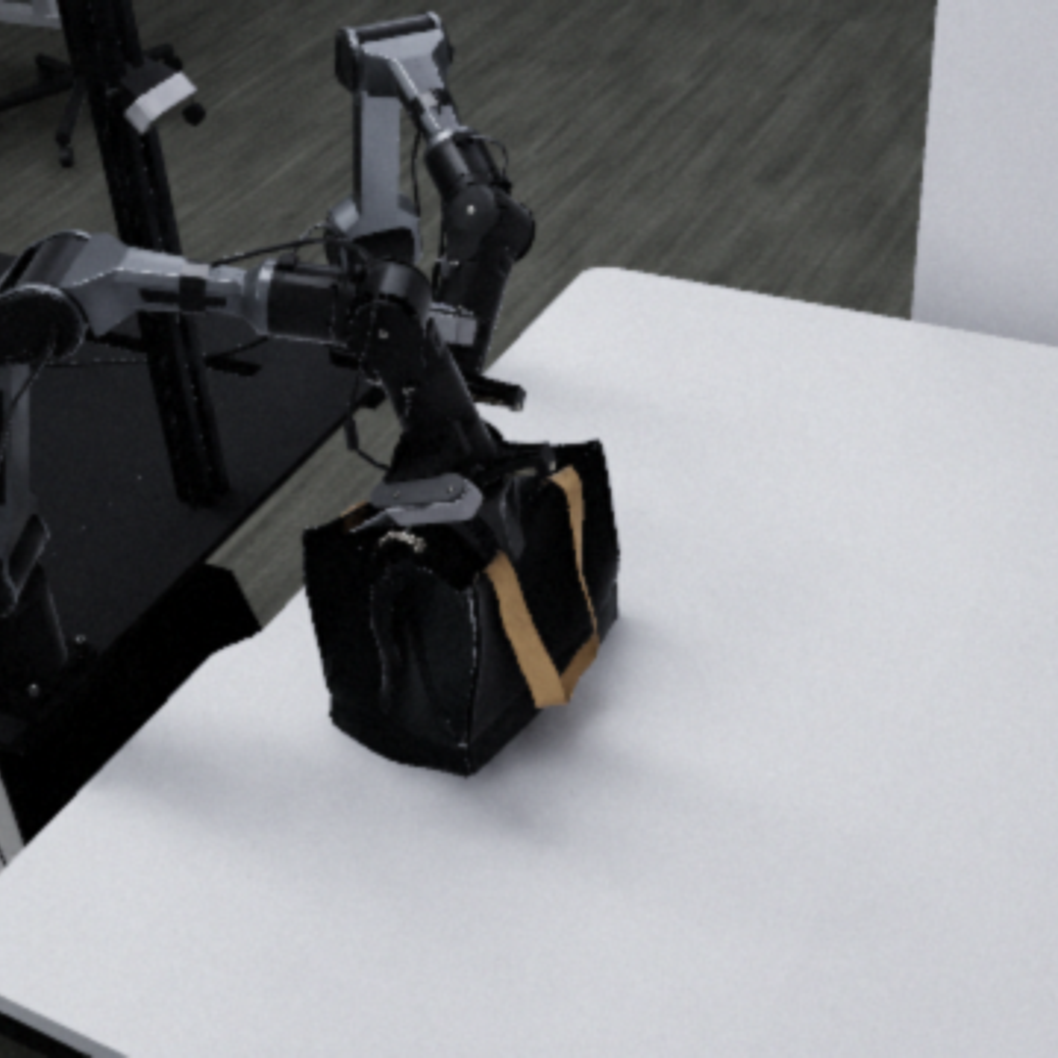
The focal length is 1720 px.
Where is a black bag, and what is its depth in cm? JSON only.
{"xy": [536, 639], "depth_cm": 137.9}
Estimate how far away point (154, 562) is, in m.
1.68
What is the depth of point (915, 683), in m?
1.46
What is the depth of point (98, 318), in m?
1.25
